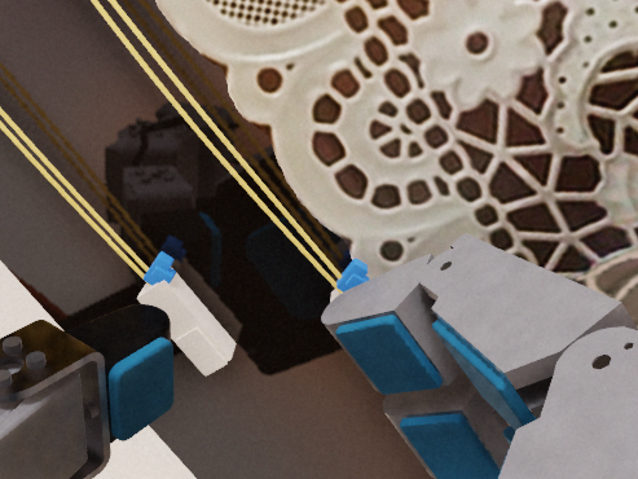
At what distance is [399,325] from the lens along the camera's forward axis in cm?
16.3

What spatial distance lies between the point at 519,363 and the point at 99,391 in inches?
3.65

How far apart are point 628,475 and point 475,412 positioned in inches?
3.35

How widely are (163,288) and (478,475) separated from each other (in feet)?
0.309

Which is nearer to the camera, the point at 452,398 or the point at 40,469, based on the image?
the point at 40,469

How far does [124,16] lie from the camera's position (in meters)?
0.160

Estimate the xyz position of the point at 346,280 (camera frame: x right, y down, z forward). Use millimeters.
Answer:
(7, 11, 187)

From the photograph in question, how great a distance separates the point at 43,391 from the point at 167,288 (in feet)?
0.168

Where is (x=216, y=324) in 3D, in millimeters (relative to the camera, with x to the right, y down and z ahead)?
(-29, 24, 202)

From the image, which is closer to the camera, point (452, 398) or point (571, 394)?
point (571, 394)

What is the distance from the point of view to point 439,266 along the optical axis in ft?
0.536

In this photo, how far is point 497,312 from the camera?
0.441ft

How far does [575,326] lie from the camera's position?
118 mm

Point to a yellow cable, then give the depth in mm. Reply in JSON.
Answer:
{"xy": [356, 275], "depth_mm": 186}

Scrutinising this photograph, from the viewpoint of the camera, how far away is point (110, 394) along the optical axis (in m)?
0.161

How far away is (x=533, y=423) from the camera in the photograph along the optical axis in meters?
0.106

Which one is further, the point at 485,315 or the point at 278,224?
the point at 278,224

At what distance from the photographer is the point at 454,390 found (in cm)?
17.9
